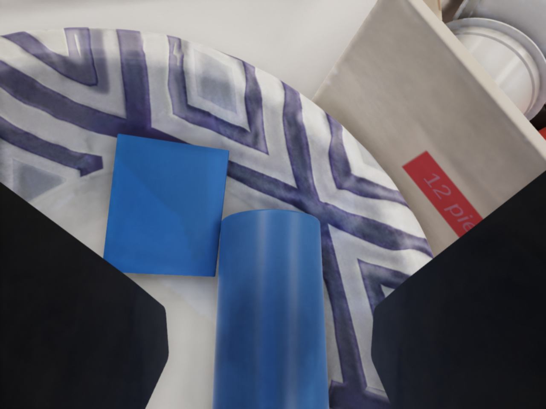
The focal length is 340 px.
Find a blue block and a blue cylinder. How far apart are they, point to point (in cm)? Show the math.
Blue block: pixel (159, 183), depth ≈ 9.2 cm
Blue cylinder: pixel (280, 347), depth ≈ 7.7 cm
Difference in the image plane ≈ 5.0 cm
Depth difference = 9.2 - 7.7 = 1.5 cm
Straight-line distance = √(difference in the image plane² + depth difference²) = √(5.0² + 1.5²) = 5.2 cm
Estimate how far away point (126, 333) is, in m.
0.051
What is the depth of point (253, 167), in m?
0.108
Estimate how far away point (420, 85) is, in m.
0.092
